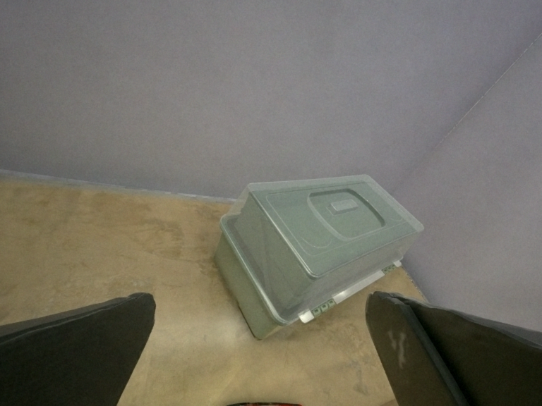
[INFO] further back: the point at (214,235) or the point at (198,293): The point at (214,235).
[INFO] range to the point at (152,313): 0.09 meters.
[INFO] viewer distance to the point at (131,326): 0.08 meters.
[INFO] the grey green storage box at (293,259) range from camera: 0.35 meters.
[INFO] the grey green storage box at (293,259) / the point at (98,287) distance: 0.32 meters.
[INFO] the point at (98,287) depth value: 0.42 meters.
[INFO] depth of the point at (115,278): 0.44 meters.
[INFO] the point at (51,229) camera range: 0.45 meters.
